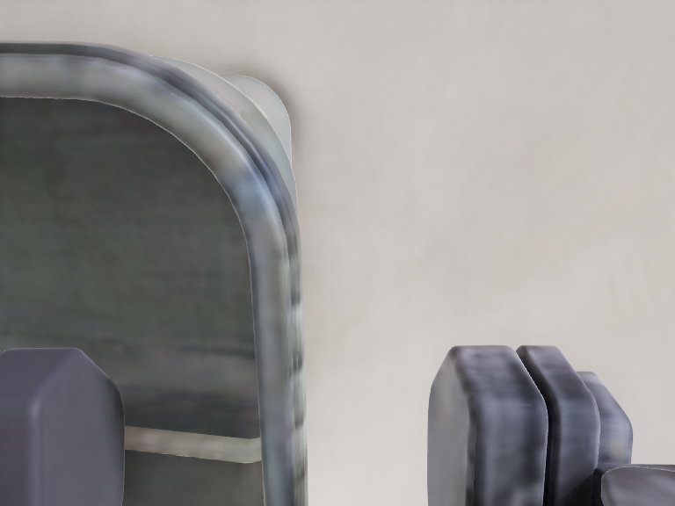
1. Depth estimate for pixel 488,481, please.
Approx. 7.2 centimetres.
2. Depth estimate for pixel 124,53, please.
Approx. 7.0 centimetres.
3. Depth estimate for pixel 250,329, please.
Approx. 15.4 centimetres.
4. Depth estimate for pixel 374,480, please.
Approx. 17.0 centimetres.
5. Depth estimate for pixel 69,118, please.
Approx. 13.8 centimetres.
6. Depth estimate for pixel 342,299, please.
Approx. 14.9 centimetres.
